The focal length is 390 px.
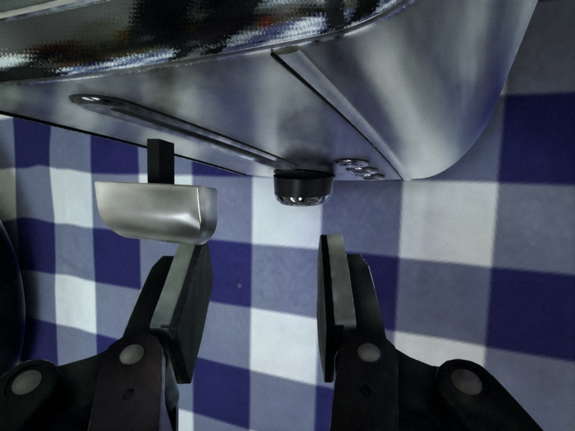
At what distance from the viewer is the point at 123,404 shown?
0.073 m

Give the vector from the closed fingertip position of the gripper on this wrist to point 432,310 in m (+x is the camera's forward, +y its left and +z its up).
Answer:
(0.074, -0.082, -0.037)

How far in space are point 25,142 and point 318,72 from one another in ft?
1.082

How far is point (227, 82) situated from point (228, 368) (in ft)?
0.751

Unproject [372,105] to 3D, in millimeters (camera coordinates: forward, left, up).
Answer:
(68, -15, 19)

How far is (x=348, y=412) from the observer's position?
0.233 ft

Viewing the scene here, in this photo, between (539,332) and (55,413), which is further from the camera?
(539,332)

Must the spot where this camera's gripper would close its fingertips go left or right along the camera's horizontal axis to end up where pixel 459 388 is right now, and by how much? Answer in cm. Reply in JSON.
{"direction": "right", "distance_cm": 4.1}

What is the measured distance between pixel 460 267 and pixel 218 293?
14.3 cm

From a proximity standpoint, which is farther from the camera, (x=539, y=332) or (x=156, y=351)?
(x=539, y=332)

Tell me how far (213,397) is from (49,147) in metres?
0.219

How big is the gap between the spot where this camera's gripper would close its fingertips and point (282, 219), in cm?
10.2

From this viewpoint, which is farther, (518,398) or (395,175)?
(518,398)

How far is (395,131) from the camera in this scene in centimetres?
9.0

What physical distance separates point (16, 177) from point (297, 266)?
0.246m

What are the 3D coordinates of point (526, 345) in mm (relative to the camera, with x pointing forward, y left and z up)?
(185, -113, -62)

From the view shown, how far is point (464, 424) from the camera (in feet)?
0.228

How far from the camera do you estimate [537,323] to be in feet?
0.598

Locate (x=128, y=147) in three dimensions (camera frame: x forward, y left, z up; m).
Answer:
(0.264, 0.108, 0.046)

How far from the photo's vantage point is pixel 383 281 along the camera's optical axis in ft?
0.680

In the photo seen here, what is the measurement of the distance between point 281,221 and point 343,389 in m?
0.156

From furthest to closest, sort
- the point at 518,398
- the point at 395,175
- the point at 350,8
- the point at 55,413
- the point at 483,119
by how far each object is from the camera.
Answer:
the point at 518,398, the point at 395,175, the point at 483,119, the point at 55,413, the point at 350,8

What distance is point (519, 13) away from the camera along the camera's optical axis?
0.064 metres

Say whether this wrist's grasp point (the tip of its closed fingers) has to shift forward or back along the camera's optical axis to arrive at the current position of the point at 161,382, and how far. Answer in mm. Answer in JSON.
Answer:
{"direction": "back", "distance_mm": 48}

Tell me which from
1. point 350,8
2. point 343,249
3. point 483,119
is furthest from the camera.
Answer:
point 483,119

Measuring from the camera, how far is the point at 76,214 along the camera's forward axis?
0.288 metres

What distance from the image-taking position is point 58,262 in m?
0.302
